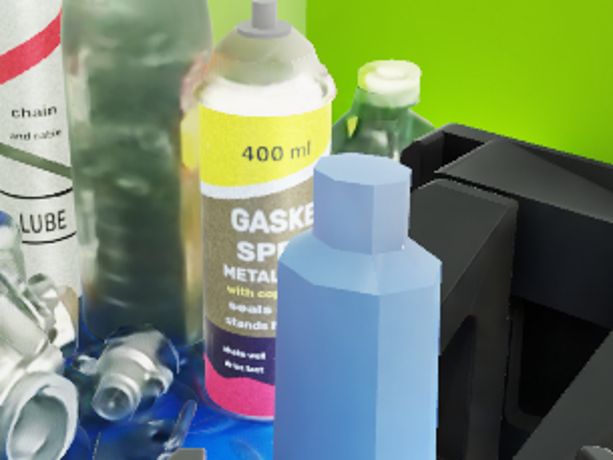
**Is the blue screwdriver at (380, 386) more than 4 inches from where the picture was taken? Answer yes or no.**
Yes.

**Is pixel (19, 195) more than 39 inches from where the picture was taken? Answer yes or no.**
No.

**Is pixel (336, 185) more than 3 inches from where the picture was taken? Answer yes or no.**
Yes.

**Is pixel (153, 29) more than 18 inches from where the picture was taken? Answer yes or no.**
Yes.

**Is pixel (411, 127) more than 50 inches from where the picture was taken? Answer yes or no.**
No.

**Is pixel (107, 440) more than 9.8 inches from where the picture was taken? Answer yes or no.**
Yes.

